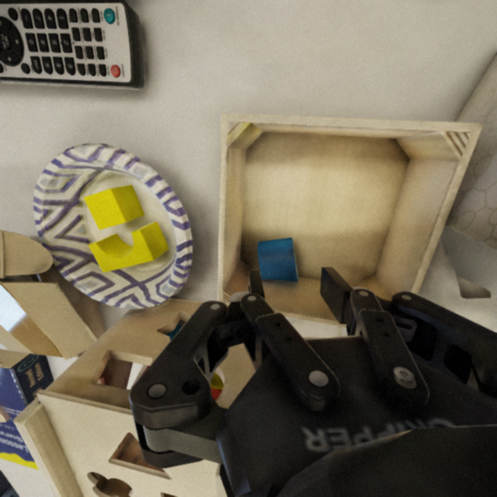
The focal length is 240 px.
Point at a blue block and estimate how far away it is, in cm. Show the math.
Location: (278, 253)
Opposite edges: (274, 239), (279, 280)
Apparent span = √((279 − 274)² + (280 − 239)²) = 41 px
Physical span ≈ 3.6 cm
Distance = focal length × physical span / apparent span = 240 × 3.6 / 41 = 21.1 cm
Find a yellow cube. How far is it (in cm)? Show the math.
Location: (118, 204)
Opposite edges: (108, 189), (120, 224)
Apparent span = √((120 − 108)² + (224 − 189)²) = 37 px
Physical span ≈ 3.0 cm
Distance = focal length × physical span / apparent span = 240 × 3.0 / 37 = 19.5 cm
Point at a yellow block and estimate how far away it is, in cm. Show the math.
Location: (147, 245)
Opposite edges: (95, 258), (164, 238)
Apparent span = √((164 − 95)² + (258 − 238)²) = 72 px
Physical span ≈ 6.6 cm
Distance = focal length × physical span / apparent span = 240 × 6.6 / 72 = 22.0 cm
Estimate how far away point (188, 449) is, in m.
0.07
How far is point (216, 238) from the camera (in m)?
0.23
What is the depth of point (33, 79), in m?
0.19
